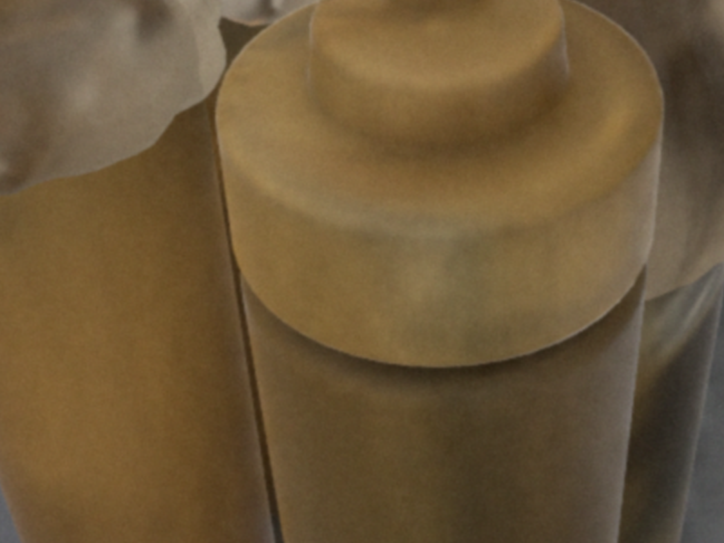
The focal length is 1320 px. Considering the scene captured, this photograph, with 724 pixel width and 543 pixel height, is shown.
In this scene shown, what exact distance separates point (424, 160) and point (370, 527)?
0.059m

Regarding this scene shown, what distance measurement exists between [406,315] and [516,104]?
2.8cm

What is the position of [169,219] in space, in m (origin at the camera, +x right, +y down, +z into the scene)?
(-0.032, -0.009, 0.224)

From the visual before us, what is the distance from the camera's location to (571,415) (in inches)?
6.83

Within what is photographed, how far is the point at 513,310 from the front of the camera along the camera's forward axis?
0.156 m

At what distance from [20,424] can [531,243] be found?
130mm

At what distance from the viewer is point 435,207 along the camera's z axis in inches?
5.87

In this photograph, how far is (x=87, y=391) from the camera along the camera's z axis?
237mm

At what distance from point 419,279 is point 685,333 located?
4.44 inches

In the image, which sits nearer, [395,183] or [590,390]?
[395,183]

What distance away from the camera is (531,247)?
0.150 m

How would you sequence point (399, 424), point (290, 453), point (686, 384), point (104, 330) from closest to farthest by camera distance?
point (399, 424) → point (290, 453) → point (104, 330) → point (686, 384)

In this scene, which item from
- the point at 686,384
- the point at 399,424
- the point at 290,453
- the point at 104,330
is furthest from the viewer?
the point at 686,384

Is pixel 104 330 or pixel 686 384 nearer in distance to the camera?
pixel 104 330

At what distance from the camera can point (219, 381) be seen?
0.842ft

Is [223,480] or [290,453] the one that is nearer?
[290,453]

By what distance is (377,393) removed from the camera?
16.7cm

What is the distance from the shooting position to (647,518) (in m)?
0.285

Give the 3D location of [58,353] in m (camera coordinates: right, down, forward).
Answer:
(-0.052, 0.014, 0.230)

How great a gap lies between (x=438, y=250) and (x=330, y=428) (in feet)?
0.125

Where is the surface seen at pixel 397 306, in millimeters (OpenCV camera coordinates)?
(4, 4, 155)

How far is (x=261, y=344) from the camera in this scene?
0.179m

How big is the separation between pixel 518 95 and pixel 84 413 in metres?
0.120
